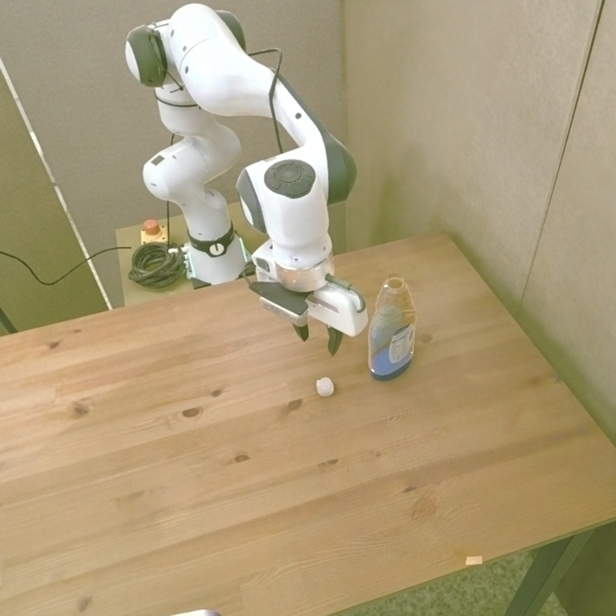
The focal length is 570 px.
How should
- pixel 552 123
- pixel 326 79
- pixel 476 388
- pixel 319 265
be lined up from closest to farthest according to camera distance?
1. pixel 319 265
2. pixel 552 123
3. pixel 476 388
4. pixel 326 79

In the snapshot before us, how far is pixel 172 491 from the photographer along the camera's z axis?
0.939 m

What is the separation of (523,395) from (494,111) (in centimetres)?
54.4

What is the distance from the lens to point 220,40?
34.76 inches

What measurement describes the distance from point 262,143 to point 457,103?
0.804m

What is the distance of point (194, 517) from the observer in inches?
35.56

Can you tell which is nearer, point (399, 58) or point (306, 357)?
point (306, 357)

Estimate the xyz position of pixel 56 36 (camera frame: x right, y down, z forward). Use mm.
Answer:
(-658, -711, 1480)

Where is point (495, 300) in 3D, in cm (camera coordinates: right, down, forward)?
(39.7, -1.6, 119.8)

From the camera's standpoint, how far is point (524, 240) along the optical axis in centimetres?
112.6

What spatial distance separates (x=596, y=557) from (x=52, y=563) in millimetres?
1075

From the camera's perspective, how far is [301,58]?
1.709m

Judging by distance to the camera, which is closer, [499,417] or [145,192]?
[499,417]

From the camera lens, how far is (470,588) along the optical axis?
148.9cm

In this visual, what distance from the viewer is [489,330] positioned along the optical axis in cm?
114.0

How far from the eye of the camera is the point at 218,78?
0.869 metres

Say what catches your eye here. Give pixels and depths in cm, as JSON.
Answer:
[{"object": "dish soap bottle", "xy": [399, 348], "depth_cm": 101.7}]

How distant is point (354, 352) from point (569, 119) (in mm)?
554
